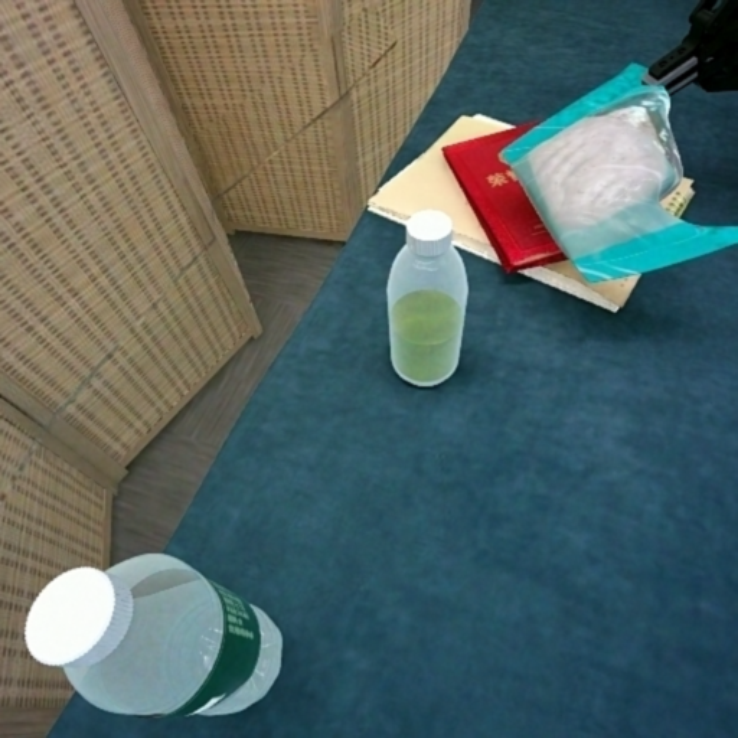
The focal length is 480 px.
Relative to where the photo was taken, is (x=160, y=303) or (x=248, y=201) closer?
(x=160, y=303)

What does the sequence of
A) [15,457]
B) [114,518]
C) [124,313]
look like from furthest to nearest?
[114,518]
[124,313]
[15,457]

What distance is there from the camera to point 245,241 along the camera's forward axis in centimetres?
168.7

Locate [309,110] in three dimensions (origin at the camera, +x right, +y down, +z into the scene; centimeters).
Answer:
(-15.8, -68.4, 127.4)

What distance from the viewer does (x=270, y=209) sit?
1.579 m

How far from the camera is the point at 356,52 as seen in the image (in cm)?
119.1

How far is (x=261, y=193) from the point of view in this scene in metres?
1.532

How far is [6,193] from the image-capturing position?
734 millimetres

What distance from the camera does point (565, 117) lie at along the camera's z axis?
46.0cm

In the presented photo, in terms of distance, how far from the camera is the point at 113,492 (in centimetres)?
117.3

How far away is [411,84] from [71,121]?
3.126 ft

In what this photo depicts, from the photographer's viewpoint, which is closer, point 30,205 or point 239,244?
point 30,205

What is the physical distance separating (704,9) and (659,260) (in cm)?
22.0

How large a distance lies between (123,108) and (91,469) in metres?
0.760

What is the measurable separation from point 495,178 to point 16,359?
85.7cm

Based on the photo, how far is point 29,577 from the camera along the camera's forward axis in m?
0.818

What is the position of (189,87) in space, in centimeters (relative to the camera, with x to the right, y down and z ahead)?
(-47.7, -74.8, 127.9)
